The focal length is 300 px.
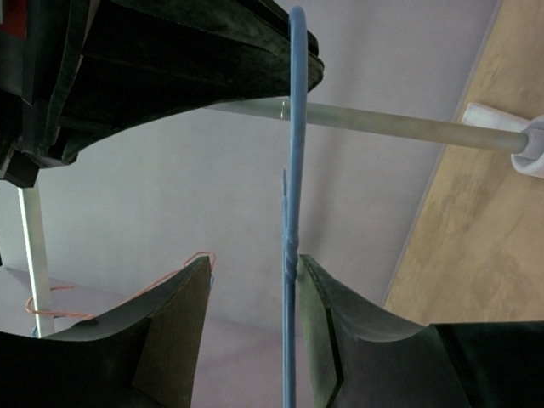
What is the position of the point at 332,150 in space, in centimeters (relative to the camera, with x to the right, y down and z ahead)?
(11.7, -10.4, 57.7)

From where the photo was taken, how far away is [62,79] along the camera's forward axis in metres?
0.090

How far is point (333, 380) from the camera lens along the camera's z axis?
0.074m

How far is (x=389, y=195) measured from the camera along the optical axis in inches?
23.37

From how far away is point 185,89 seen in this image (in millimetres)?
120

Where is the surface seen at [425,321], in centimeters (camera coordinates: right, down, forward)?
(23.8, 18.3, 46.6)

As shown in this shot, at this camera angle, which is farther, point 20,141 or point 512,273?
point 512,273

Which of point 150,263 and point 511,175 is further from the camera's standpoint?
point 150,263

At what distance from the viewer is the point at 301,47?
0.075 metres

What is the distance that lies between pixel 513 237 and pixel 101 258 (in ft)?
2.667

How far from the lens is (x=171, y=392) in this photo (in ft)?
0.296

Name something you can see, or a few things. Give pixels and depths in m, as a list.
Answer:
- blue hanger [288,376]: 0.127 m
- pink hanger [27,304]: 0.397 m

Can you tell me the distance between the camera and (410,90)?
0.523 m

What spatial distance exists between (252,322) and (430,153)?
0.560 m

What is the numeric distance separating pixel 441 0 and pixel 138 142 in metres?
0.595

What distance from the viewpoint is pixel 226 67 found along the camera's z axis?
0.110 metres

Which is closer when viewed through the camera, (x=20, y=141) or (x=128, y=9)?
(x=128, y=9)

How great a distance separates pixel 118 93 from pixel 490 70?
509 millimetres
